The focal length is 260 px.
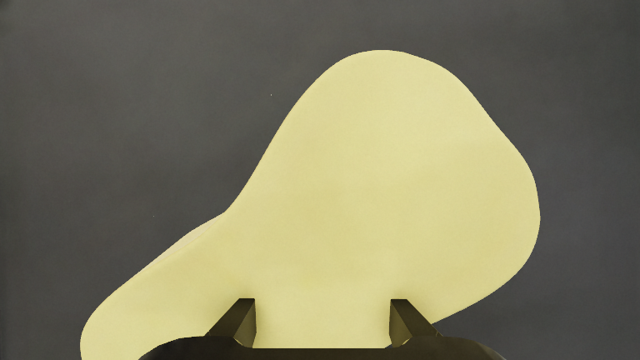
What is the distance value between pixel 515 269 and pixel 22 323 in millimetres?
499

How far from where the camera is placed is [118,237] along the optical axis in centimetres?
30.7

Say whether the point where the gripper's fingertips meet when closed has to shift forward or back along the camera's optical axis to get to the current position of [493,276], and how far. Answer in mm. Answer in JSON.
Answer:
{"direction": "back", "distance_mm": 19}

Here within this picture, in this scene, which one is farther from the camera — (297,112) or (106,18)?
(106,18)

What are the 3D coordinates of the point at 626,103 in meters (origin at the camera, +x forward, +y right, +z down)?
(0.293, 0.348, -0.087)

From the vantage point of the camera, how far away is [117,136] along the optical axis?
0.312 metres

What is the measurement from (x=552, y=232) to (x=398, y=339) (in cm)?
29.0

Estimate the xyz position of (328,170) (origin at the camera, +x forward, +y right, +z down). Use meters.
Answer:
(0.106, 0.004, -0.004)

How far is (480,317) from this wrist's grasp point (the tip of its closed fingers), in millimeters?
256

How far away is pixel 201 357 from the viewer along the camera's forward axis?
0.026m

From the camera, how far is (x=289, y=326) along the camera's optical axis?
4.79 inches

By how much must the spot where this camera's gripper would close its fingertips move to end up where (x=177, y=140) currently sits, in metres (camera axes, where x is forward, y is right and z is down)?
(0.175, -0.172, -0.105)

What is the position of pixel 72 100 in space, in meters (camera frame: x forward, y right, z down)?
(0.316, -0.304, -0.098)

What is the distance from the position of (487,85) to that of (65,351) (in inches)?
23.04

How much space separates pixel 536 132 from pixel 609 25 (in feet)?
0.497

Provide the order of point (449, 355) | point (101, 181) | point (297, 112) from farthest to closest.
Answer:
1. point (101, 181)
2. point (297, 112)
3. point (449, 355)

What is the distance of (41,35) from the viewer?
0.321m

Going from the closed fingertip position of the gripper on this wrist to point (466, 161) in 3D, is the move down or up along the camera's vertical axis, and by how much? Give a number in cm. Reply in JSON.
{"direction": "up", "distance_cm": 6.5}

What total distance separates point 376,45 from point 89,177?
0.379 metres

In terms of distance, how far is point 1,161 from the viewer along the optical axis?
0.316m

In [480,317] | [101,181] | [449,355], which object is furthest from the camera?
[101,181]

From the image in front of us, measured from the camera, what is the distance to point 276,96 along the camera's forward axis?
0.307 metres

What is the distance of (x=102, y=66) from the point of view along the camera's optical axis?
0.317 meters

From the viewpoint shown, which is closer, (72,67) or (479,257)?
(479,257)

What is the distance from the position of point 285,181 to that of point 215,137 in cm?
23.5

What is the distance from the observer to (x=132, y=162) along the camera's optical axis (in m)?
0.310
